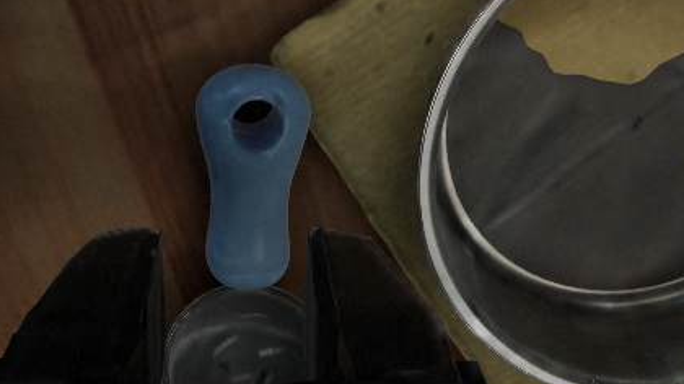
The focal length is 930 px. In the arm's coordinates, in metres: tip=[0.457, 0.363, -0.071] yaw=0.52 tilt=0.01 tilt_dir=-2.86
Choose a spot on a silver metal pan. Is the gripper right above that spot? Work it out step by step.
Silver metal pan: pixel (591, 199)
Going straight down, the gripper lands at: (237, 221)
Gap right in the picture ≈ 0.074 m
Gap up in the picture ≈ 0.000 m
Picture right, in the arm's axes = (cos(yaw), sin(yaw)) = (cos(0.52), sin(0.52)) = (0.868, 0.497)
Picture up, in the arm's axes = (-sin(yaw), cos(yaw)) = (-0.497, 0.868)
Move = gap right × picture right + gap up × picture up = 0.074 × (0.868, 0.497) + 0.000 × (-0.497, 0.868) = (0.064, 0.037) m
Target = tip + move = (0.457, 0.363) + (0.064, 0.037) = (0.521, 0.400) m
Distance to move = √(0.064² + 0.037²) = 0.074 m
Lined up (within 0.02 m)? 0.074 ≥ 0.02, so no
